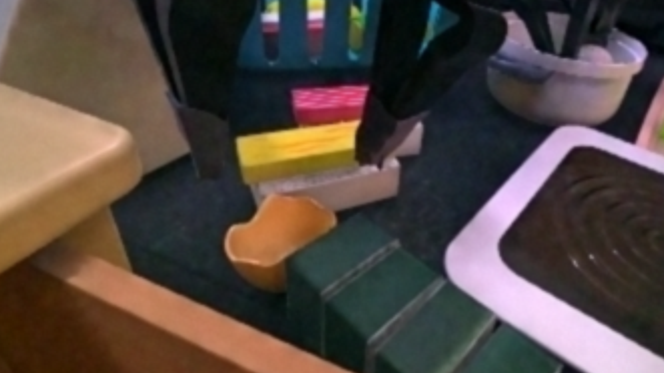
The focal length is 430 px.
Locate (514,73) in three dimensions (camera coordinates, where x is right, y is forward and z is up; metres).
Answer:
(0.124, 0.264, 0.076)

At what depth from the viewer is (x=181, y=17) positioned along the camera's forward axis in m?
0.099

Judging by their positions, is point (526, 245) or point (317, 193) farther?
point (317, 193)

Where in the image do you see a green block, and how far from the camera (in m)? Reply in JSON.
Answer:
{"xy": [350, 243], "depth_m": 0.164}

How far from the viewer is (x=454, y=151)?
0.894 feet

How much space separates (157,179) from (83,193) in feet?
0.593

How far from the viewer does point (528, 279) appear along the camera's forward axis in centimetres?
15.0

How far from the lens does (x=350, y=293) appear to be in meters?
0.147

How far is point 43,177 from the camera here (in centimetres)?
7.7

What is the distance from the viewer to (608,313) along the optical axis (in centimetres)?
13.7

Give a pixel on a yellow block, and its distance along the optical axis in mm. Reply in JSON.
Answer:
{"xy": [301, 155], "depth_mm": 211}

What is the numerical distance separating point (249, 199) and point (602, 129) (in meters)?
0.257

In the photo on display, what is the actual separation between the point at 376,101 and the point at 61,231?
12.0 cm

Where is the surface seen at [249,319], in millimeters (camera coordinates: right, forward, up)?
(-27, 186, -50)

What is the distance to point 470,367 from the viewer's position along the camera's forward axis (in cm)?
12.5

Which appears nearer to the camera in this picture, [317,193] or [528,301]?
[528,301]

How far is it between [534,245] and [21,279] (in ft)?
0.494

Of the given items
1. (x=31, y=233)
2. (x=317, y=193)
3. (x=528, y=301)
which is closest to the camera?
(x=31, y=233)

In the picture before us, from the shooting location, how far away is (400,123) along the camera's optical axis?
0.165m
